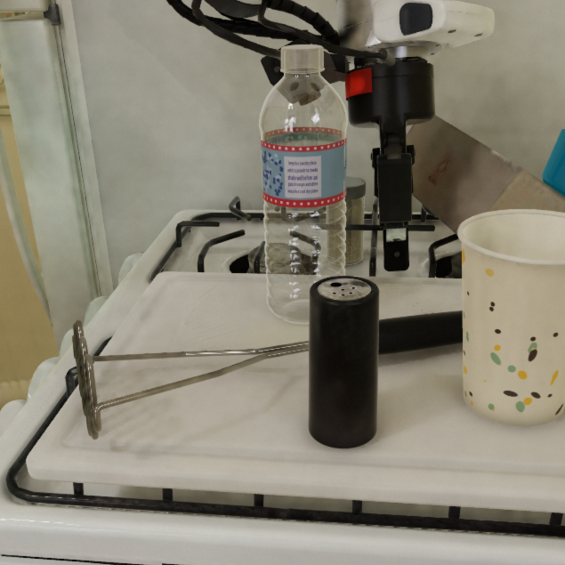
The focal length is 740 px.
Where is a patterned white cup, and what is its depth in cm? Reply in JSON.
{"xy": [523, 272], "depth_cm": 38.8}
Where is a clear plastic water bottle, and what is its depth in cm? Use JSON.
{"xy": [296, 261], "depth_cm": 53.9}
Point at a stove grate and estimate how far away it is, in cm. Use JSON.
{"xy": [180, 234], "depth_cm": 84.6}
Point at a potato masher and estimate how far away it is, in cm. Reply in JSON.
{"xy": [78, 350], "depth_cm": 45.1}
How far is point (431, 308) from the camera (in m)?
0.588
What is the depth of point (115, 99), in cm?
95.3
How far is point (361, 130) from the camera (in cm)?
94.2
